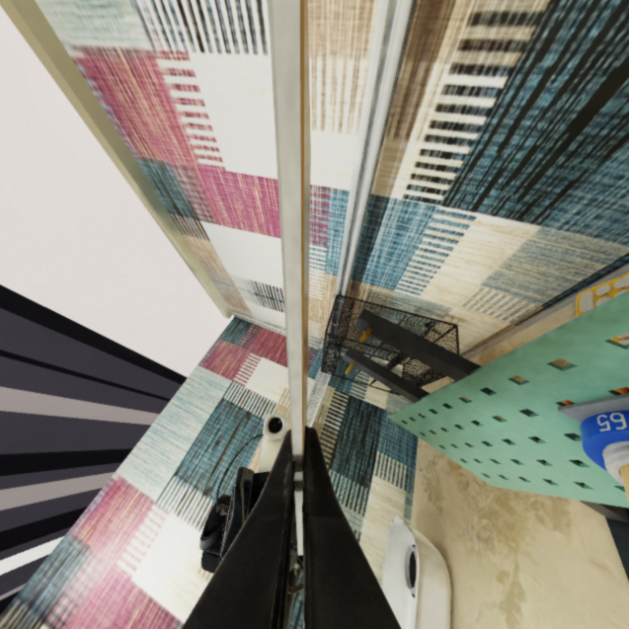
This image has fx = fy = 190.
distance from camera to the black mesh container @ (328, 363) (metres) = 0.629
the pegboard @ (546, 463) farther than the flat panel @ (297, 220) by (metres) = 0.156
the surface at (511, 555) rearward offset from the surface at (550, 349) (metres) = 0.157
